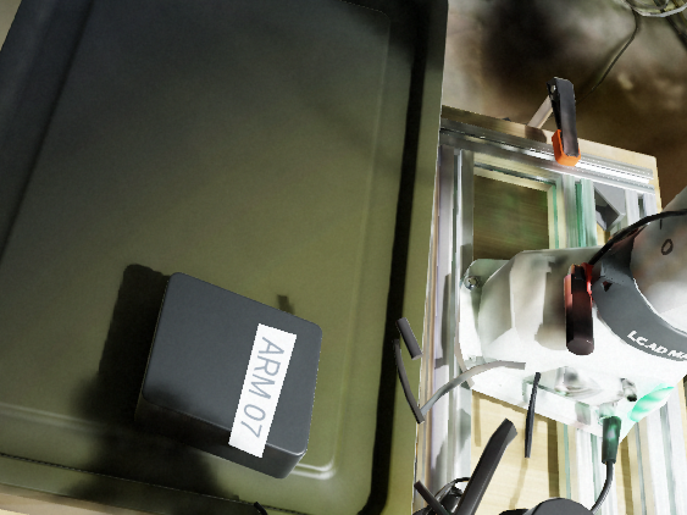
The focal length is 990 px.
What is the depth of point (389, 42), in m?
0.967
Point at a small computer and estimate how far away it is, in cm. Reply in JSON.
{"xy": [253, 374], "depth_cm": 68.1}
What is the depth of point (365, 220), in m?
0.841
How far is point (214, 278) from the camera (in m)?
0.774
